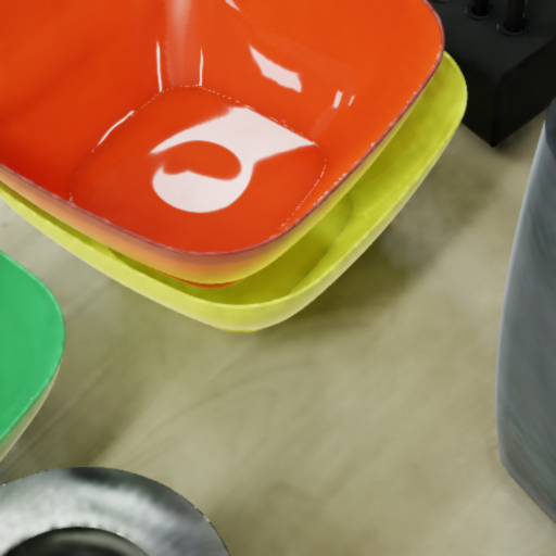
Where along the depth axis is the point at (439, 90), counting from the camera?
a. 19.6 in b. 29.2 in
b. 29.2 in
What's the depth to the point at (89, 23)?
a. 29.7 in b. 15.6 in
a. 29.7 in
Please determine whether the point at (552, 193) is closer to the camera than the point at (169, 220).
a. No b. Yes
b. Yes
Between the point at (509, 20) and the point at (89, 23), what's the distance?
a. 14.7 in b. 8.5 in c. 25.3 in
b. 8.5 in
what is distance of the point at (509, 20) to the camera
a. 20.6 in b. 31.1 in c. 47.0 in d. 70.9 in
b. 31.1 in
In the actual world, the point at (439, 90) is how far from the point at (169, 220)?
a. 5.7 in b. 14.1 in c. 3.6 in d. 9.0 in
a. 5.7 in
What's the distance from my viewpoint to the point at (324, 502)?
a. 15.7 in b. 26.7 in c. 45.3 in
b. 26.7 in
